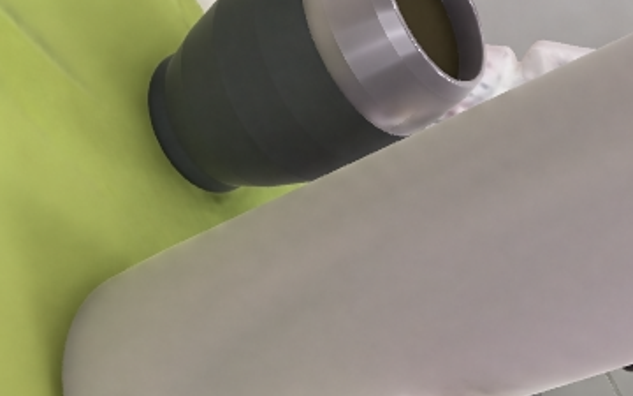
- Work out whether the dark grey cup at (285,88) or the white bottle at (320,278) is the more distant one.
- Of the dark grey cup at (285,88) and the white bottle at (320,278), the one with the larger depth is the dark grey cup.
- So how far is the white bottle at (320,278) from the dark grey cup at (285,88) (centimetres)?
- A string stretched from the white bottle at (320,278) to the dark grey cup at (285,88) would measure 10.7 centimeters.
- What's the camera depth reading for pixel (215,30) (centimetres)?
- Pixel (215,30) appears at a camera distance of 41.6 centimeters.
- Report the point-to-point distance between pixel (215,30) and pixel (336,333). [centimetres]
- From pixel (215,30) to pixel (336,333) it is 15.1 centimeters.
